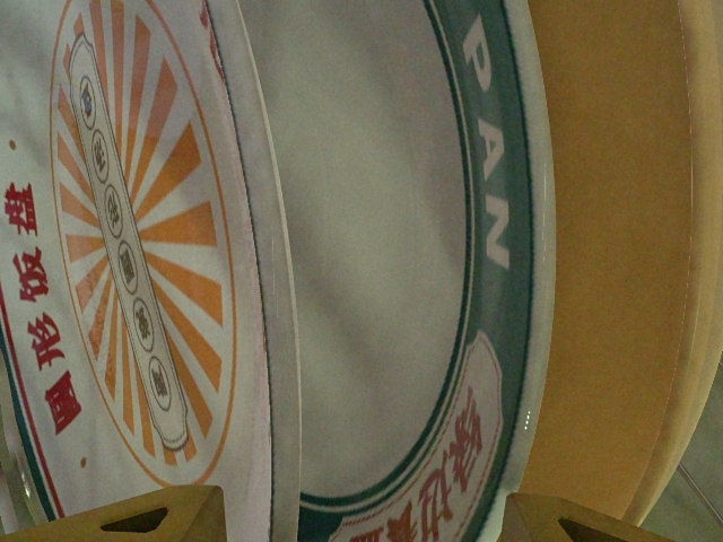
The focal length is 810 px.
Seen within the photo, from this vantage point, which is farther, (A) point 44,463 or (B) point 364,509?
(A) point 44,463

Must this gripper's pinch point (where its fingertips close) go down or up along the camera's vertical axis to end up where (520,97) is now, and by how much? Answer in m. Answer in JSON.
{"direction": "up", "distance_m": 0.050}

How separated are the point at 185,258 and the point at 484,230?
0.171 feet

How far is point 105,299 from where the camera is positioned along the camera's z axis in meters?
0.180

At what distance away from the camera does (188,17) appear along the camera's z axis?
0.118m

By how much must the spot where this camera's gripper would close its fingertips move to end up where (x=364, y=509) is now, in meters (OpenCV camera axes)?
(0.000, 0.016, 0.057)

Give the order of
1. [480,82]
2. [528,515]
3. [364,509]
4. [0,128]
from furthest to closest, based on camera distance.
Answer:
[0,128], [364,509], [480,82], [528,515]

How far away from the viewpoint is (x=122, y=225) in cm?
16.1

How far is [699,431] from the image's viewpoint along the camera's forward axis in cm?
25.1

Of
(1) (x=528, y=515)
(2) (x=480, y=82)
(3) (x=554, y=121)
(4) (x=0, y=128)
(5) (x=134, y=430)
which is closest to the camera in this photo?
(1) (x=528, y=515)

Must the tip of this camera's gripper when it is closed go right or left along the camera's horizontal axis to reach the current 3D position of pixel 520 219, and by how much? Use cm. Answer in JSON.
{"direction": "right", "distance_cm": 1.8}

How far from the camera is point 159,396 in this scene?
0.526 feet

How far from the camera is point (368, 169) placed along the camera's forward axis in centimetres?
14.6

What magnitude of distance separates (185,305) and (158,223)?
0.63 inches

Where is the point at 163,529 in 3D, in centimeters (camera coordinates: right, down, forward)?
(-1.9, 2.5, 7.9)

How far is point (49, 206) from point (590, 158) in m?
0.142

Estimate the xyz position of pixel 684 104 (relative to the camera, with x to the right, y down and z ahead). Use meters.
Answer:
(0.042, -0.022, 0.105)

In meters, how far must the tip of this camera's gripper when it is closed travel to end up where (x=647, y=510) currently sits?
0.035

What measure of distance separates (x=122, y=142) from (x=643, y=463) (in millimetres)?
107

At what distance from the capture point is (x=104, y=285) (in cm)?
17.9

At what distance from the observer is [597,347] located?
135mm

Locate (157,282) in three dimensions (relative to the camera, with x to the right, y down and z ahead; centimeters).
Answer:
(-3.8, 0.2, 15.0)

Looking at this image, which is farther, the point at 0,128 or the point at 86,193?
the point at 0,128

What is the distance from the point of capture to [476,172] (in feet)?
0.379

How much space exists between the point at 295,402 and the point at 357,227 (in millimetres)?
71

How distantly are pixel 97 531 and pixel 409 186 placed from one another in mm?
78
